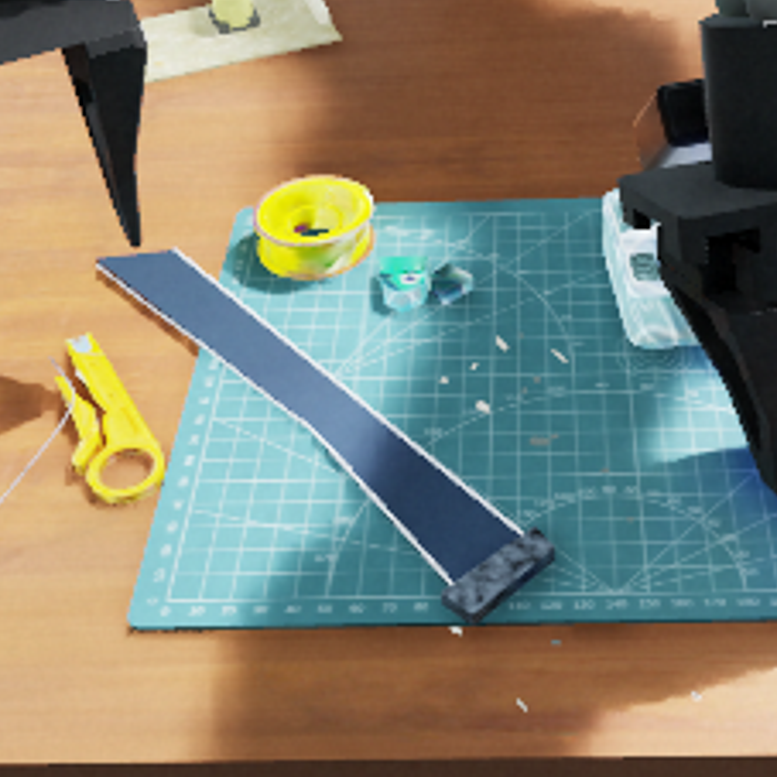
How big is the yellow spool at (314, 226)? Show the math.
True size: about 4.5 cm
Edge pixels: (257, 232), (368, 222)
Size in pixels = sqrt((368 - 257)^2 + (232 - 222)^2) = 111 px
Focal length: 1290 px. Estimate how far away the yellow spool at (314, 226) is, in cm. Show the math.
Depth = focal length * true size / size in pixels = 1290 * 4.5 / 111 = 52.3 cm
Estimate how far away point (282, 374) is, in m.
0.477
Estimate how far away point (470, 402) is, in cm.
46.5
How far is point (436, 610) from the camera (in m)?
0.398
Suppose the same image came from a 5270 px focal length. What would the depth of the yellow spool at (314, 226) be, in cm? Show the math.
Depth = focal length * true size / size in pixels = 5270 * 4.5 / 111 = 213.6 cm
